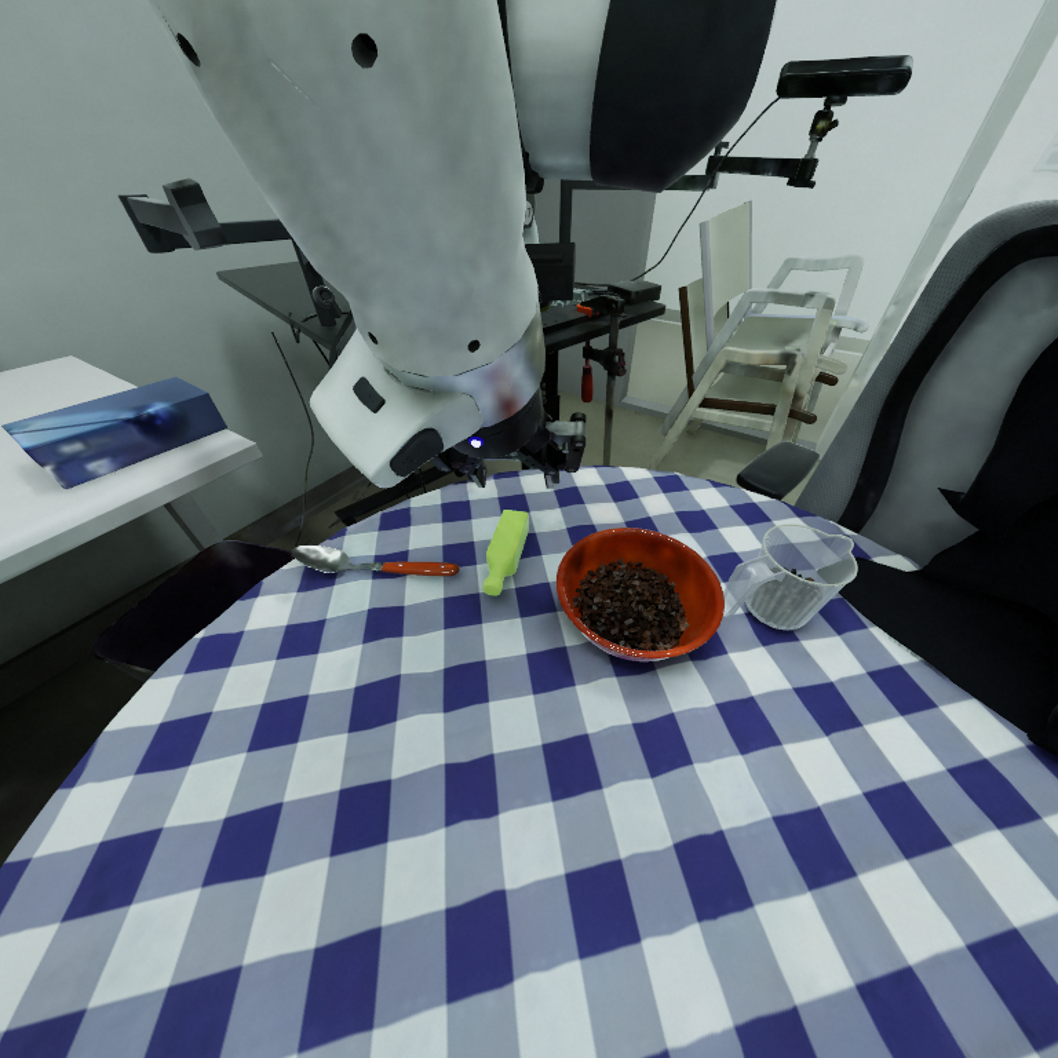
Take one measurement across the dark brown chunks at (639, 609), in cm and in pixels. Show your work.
Real size ≈ 11.7 cm
Endpoints: (583, 579), (683, 632)
Apparent size = √((683 - 583)² + (632 - 579)²) = 113 px
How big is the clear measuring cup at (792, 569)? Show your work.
Real size ≈ 11.1 cm
Endpoints: (779, 629), (803, 524)
Apparent size = √((803 - 779)² + (629 - 524)²) = 108 px
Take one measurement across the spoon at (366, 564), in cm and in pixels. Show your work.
Real size ≈ 18.4 cm
Endpoints: (293, 555), (450, 576)
Apparent size = √((450 - 293)² + (576 - 555)²) = 158 px
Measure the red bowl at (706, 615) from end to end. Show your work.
Real size ≈ 16.0 cm
Endpoints: (557, 594), (722, 594)
Apparent size = 722 - 557 = 165 px
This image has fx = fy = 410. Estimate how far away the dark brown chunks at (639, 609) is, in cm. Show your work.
Distance from the camera = focal length × real size / apparent size = 410 × 11.7 / 113 = 42.5 cm
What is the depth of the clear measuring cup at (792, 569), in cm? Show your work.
Distance from the camera = focal length × real size / apparent size = 410 × 11.1 / 108 = 42.1 cm
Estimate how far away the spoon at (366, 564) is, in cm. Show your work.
Distance from the camera = focal length × real size / apparent size = 410 × 18.4 / 158 = 47.7 cm
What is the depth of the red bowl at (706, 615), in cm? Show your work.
Distance from the camera = focal length × real size / apparent size = 410 × 16.0 / 165 = 39.8 cm
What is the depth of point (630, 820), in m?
0.31
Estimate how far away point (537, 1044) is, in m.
0.23
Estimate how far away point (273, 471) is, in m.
1.50
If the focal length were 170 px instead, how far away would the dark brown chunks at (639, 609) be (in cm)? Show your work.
Distance from the camera = focal length × real size / apparent size = 170 × 11.7 / 113 = 17.6 cm
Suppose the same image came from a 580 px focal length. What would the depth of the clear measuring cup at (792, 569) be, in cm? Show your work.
Distance from the camera = focal length × real size / apparent size = 580 × 11.1 / 108 = 59.6 cm
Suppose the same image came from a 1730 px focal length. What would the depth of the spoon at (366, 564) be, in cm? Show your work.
Distance from the camera = focal length × real size / apparent size = 1730 × 18.4 / 158 = 201.5 cm
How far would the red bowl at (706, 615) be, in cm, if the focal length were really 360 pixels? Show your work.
Distance from the camera = focal length × real size / apparent size = 360 × 16.0 / 165 = 34.9 cm
